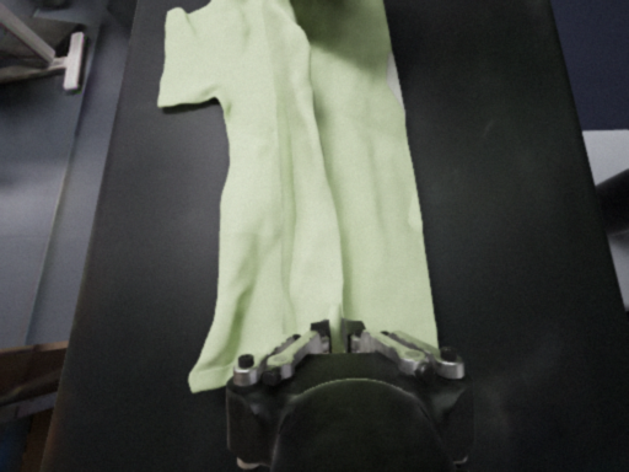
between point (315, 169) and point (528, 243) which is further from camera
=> point (528, 243)
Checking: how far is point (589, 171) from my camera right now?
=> 32.7 centimeters
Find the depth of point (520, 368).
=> 28.8 centimeters
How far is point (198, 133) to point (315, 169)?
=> 22.4 centimeters
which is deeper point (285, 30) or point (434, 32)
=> point (434, 32)
